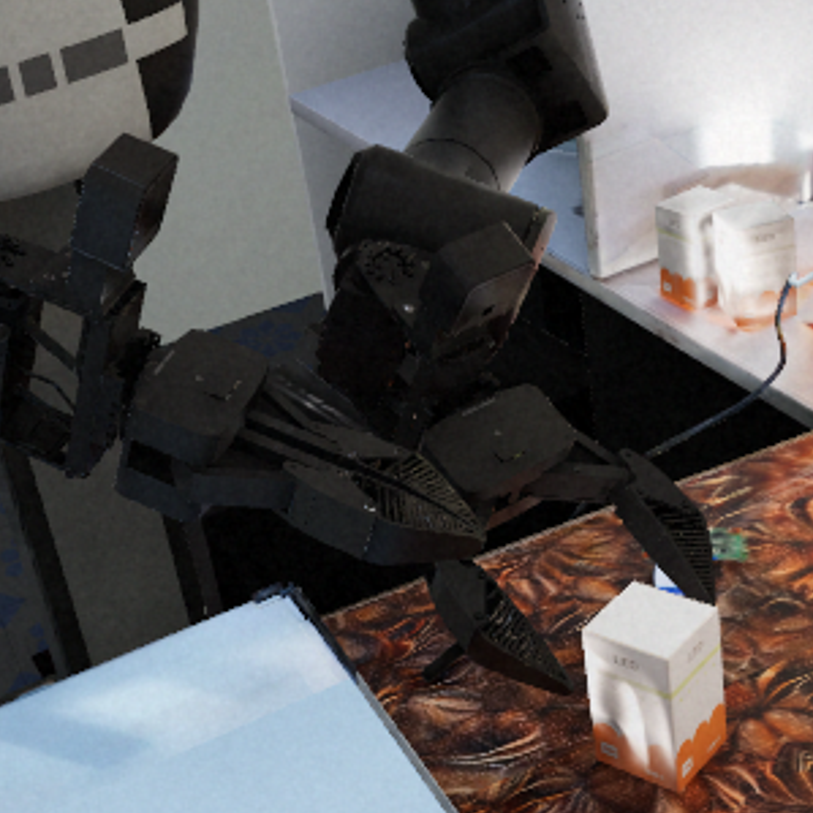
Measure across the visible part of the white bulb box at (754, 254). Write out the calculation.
Real size ~ 9.9 cm
Edges: (752, 204), (759, 323)
Size in the image = sqrt((759 - 752)**2 + (323 - 204)**2) = 119 px
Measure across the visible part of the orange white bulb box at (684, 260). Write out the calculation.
Real size ~ 10.0 cm
Edges: (676, 301), (701, 187)
Size in the image = sqrt((701 - 676)**2 + (301 - 187)**2) = 117 px
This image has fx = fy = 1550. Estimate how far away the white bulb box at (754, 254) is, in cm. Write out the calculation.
Distance = focal length * real size / size in the image = 1550 * 9.9 / 119 = 128.9 cm
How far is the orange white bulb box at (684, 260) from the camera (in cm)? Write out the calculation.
Distance = focal length * real size / size in the image = 1550 * 10.0 / 117 = 132.5 cm
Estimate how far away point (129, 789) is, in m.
0.757
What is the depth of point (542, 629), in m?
0.939
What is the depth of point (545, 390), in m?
1.897
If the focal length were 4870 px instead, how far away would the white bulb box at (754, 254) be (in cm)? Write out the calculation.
Distance = focal length * real size / size in the image = 4870 * 9.9 / 119 = 405.2 cm
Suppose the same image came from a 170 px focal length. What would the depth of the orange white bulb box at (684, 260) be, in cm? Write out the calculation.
Distance = focal length * real size / size in the image = 170 * 10.0 / 117 = 14.5 cm
